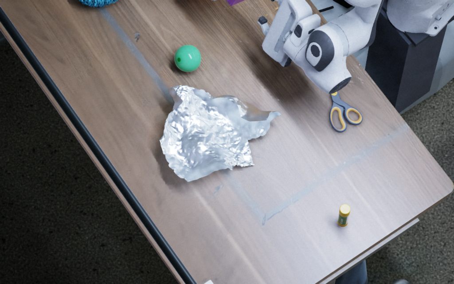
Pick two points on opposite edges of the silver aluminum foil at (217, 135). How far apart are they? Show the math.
True size ≈ 21.5 cm
Edges: (209, 174), (226, 95)
Apparent size = sqrt((226 - 209)^2 + (174 - 95)^2) = 81 px
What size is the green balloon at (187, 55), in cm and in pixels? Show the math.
True size ≈ 7.0 cm
Edges: (187, 44), (187, 71)
Apparent size = 71 - 44 = 27 px
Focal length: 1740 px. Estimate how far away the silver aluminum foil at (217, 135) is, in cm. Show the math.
Depth = focal length * true size / apparent size = 1740 * 21.5 / 81 = 461.9 cm
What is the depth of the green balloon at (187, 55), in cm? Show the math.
Depth = focal length * true size / apparent size = 1740 * 7.0 / 27 = 451.1 cm
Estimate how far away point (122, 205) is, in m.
5.353
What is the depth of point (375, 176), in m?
4.473
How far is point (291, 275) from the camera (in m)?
4.377
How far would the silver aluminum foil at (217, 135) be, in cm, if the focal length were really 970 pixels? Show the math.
Depth = focal length * true size / apparent size = 970 * 21.5 / 81 = 257.5 cm
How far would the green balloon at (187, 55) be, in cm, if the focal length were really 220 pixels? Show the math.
Depth = focal length * true size / apparent size = 220 * 7.0 / 27 = 57.0 cm
